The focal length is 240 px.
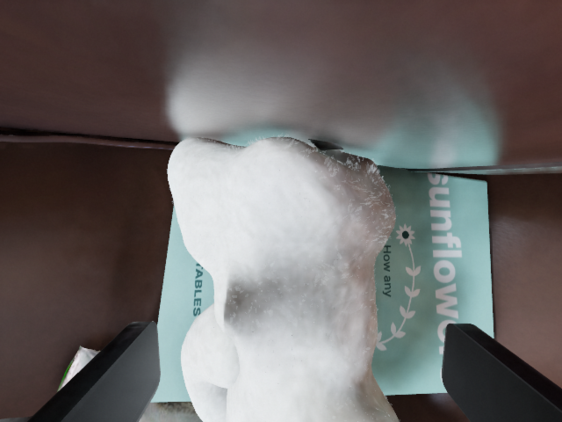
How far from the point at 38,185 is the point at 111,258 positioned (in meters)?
0.060

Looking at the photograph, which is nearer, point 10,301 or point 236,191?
point 236,191

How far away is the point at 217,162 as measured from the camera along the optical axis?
100mm

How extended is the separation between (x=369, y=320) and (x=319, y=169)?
62 millimetres

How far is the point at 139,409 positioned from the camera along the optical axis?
62 millimetres

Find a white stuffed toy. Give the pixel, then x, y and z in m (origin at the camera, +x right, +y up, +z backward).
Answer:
(299, 310), at (0.007, -0.034, -0.082)

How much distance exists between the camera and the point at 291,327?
83 mm

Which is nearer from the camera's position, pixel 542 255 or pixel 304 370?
pixel 304 370

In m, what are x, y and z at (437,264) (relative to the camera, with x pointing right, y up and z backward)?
(0.117, -0.040, -0.178)

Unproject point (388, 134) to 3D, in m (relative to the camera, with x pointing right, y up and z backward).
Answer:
(0.037, 0.026, -0.081)

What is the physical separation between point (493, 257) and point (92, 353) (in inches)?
11.43

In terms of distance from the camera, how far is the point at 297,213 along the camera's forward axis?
7.7cm

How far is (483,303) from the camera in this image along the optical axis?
18.0cm

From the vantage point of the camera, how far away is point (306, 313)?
0.268ft

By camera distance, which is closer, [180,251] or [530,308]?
[180,251]

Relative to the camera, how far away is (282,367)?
8.2 centimetres

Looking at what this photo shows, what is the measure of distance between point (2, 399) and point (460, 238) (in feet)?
1.010

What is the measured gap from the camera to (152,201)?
0.165 metres
